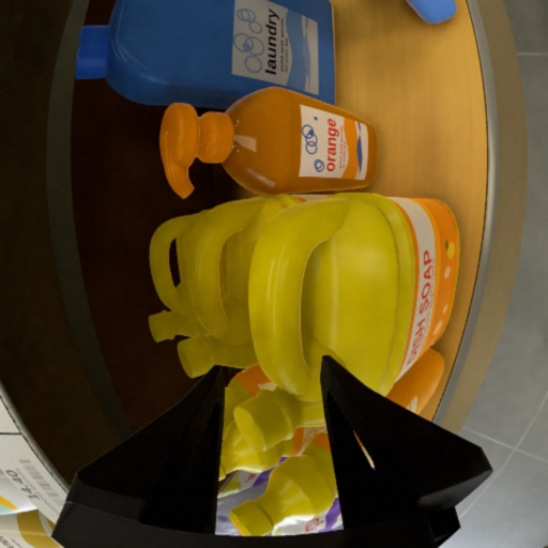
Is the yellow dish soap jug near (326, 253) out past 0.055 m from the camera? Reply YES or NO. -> YES
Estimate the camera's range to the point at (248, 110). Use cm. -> The point at (248, 110) sits about 17 cm away.
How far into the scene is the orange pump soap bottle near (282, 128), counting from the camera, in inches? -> About 7 in.
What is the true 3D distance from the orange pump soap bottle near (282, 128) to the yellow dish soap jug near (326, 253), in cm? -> It's about 10 cm.
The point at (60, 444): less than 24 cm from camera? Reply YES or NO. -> YES
